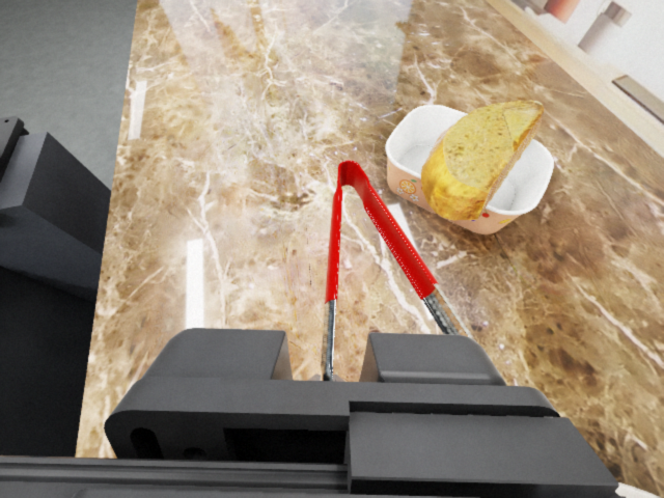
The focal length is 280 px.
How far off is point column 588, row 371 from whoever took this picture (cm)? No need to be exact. 25
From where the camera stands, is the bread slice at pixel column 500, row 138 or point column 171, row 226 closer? bread slice at pixel column 500, row 138
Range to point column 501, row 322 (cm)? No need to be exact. 28
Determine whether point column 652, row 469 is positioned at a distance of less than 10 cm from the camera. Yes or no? No
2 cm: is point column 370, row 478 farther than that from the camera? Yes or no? Yes
